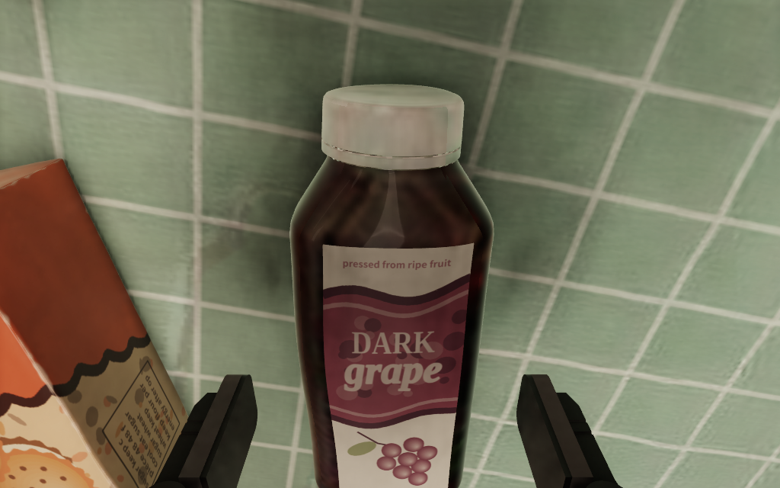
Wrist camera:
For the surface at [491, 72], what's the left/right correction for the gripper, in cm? Maybe 3 centimetres to the right.
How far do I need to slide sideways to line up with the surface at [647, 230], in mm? Close to 97 millimetres to the right.
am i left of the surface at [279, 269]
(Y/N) N
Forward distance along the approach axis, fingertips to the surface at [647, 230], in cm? I'd say 4 centimetres.
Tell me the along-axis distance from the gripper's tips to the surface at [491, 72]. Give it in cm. 4 centimetres more.
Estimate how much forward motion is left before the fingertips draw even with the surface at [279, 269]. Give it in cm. Still 4 centimetres.
